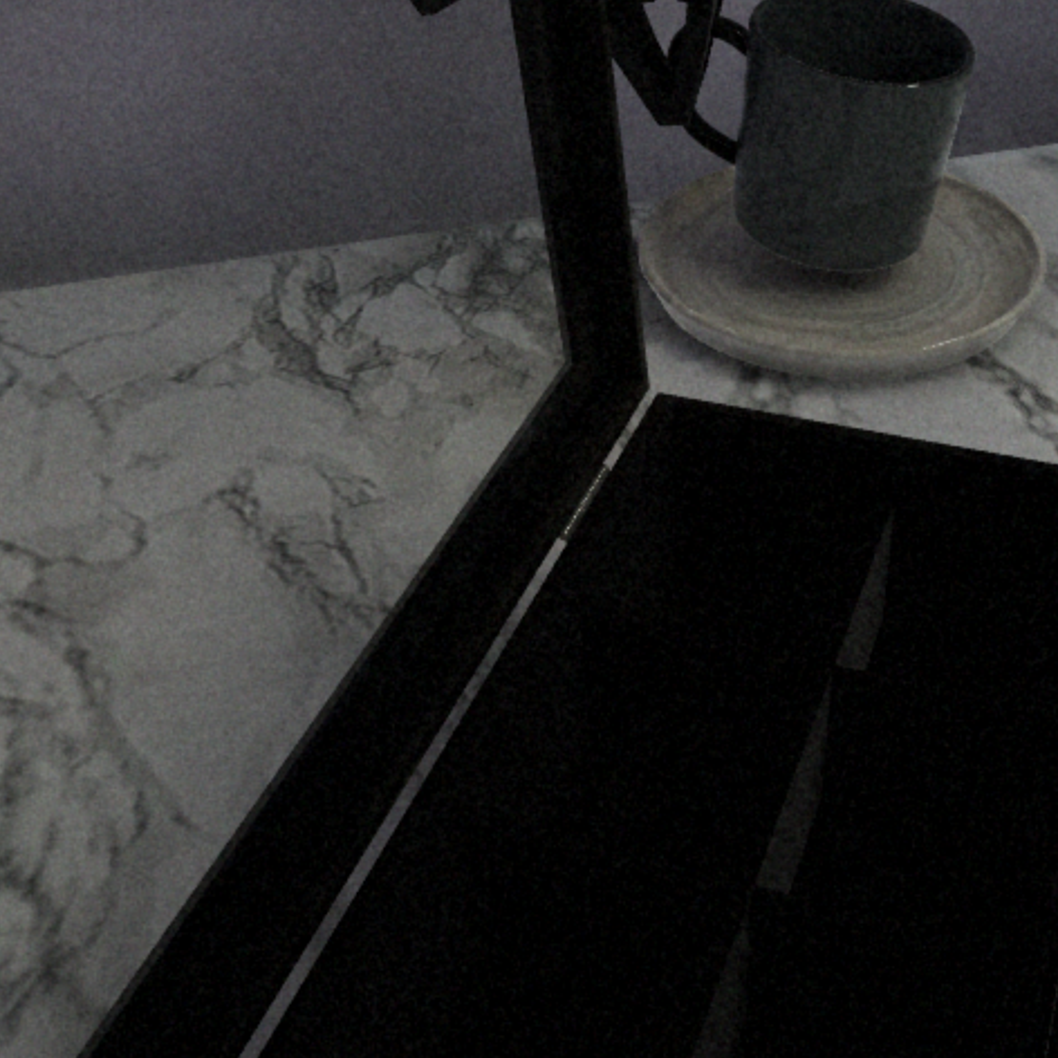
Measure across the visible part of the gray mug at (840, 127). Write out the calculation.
Physical span ≈ 9.1 cm
Endpoints: (742, 100), (947, 157)
Apparent span = √((947 - 742)² + (157 - 100)²) = 213 px
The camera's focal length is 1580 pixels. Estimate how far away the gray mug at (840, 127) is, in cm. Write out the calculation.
Depth = focal length · physical span / apparent span = 1580 · 9.1 / 213 = 67.5 cm
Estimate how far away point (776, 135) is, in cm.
65.6
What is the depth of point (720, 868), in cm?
46.4
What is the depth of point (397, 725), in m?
0.396
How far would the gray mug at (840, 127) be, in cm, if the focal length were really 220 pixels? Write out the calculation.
Depth = focal length · physical span / apparent span = 220 · 9.1 / 213 = 9.4 cm
